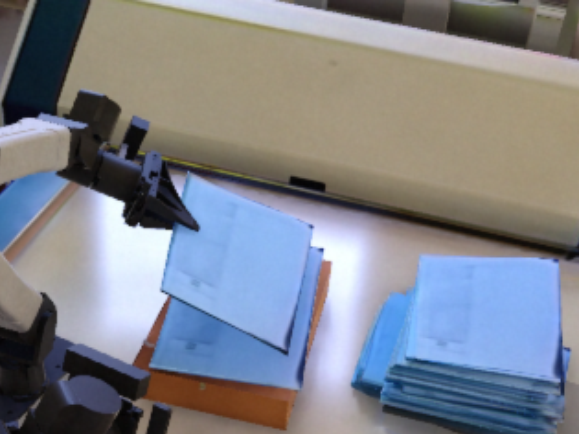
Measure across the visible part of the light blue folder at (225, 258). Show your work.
Real span ≈ 19.8 cm
Edges: (171, 235), (301, 291)
Span in the image = sqrt((301 - 171)^2 + (291 - 235)^2) = 142 px
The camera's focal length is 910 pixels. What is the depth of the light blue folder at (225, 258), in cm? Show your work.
Distance = focal length * real span / span in the image = 910 * 19.8 / 142 = 126.9 cm
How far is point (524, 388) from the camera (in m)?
1.19
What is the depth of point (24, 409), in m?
1.22
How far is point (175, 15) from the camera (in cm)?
176.4
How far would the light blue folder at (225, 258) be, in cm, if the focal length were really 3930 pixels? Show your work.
Distance = focal length * real span / span in the image = 3930 * 19.8 / 142 = 548.0 cm
